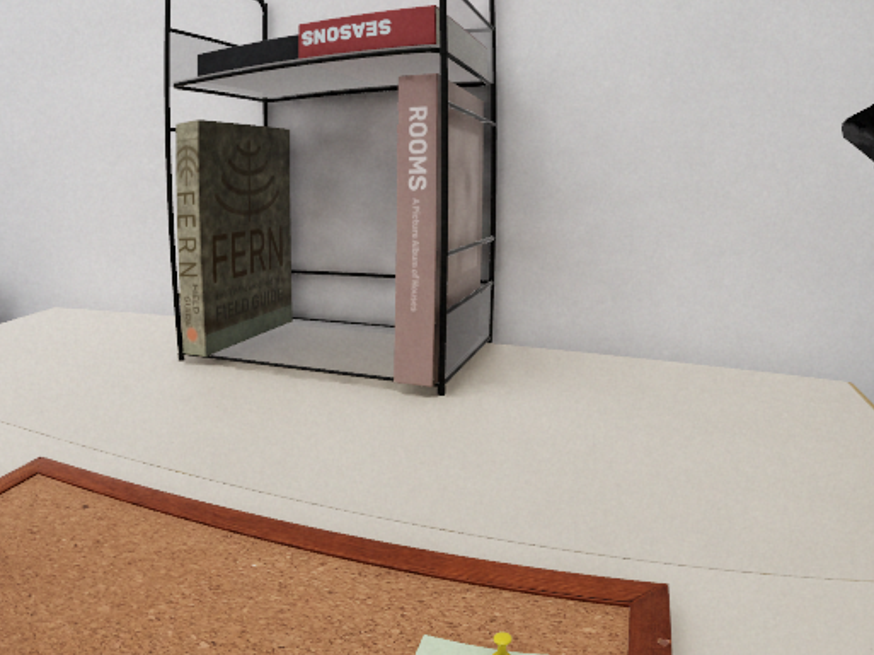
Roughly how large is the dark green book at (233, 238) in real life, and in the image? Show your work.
Physical span ≈ 24.8 cm
Edge pixels: (231, 122), (236, 344)
Apparent span = √((236 − 231)² + (344 − 122)²) = 222 px
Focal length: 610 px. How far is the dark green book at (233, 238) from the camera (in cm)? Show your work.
Distance = focal length × physical span / apparent span = 610 × 24.8 / 222 = 68.1 cm
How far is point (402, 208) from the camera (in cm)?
50.7
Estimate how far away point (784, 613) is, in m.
0.232
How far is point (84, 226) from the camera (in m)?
0.924
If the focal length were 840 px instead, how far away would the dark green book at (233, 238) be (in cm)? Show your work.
Distance = focal length × physical span / apparent span = 840 × 24.8 / 222 = 93.8 cm
